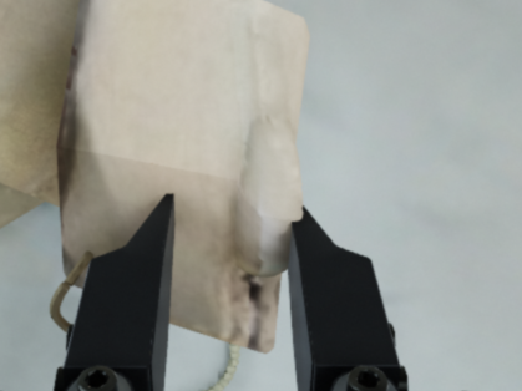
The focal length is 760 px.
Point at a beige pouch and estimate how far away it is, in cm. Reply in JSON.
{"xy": [207, 74], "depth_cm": 15.9}
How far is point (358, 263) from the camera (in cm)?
13.0
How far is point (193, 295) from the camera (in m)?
0.174
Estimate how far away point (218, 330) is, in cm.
17.7
